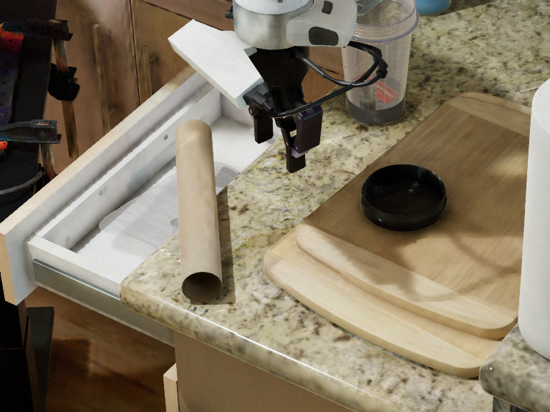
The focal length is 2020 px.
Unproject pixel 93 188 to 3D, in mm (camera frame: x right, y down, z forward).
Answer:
(-230, -22, 2553)

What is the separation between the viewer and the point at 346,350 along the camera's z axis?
7.241ft

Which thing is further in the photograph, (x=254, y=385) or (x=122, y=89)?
(x=122, y=89)

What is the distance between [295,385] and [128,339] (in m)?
1.231

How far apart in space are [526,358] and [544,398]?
0.053 metres

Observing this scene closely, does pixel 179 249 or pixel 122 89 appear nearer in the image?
pixel 179 249

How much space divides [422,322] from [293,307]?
0.496ft

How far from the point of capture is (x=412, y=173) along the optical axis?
7.775 ft

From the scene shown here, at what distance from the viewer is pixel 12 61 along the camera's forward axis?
9.275ft

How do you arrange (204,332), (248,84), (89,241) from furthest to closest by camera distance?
1. (89,241)
2. (204,332)
3. (248,84)

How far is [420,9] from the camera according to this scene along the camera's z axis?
2.691 m

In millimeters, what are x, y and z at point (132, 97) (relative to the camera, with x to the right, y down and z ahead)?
(-218, -165, 3076)

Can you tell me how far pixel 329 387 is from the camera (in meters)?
2.178

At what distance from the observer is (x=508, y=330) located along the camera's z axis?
7.179ft

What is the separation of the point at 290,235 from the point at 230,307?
0.409 feet

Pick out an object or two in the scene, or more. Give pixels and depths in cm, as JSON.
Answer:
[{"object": "brown cylinder", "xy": [201, 190], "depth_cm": 235.6}, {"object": "wooden board", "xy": [458, 356], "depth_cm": 217.1}]

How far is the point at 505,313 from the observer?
7.204 ft

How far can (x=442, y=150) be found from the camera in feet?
7.939
